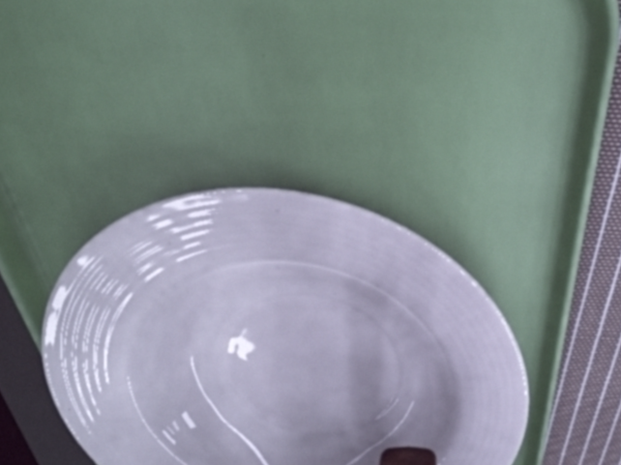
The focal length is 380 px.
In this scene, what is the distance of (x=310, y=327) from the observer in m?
0.200

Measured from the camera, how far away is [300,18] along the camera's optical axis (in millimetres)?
154

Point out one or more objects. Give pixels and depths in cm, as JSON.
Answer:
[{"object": "white deep plate", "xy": [255, 300], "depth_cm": 20.1}]

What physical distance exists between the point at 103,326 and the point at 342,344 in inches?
3.94

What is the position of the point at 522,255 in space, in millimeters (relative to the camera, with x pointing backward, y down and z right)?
(-158, 11, 100)

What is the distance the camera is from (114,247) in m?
0.173

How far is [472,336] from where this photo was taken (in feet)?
0.472

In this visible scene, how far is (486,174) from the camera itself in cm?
15.1

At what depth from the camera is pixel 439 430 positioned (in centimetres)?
18.2

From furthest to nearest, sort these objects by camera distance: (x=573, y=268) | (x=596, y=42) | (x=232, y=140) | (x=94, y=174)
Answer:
(x=94, y=174), (x=232, y=140), (x=573, y=268), (x=596, y=42)

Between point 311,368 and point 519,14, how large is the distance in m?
0.189

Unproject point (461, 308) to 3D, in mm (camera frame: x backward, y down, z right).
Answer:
(-140, 30, 61)

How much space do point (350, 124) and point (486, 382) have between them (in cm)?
12.6

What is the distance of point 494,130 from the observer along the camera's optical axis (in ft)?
0.470

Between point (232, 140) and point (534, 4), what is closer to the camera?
point (534, 4)

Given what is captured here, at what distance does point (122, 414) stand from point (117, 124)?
134 millimetres

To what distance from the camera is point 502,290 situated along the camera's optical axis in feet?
0.549

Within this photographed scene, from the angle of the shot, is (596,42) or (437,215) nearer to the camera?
(596,42)
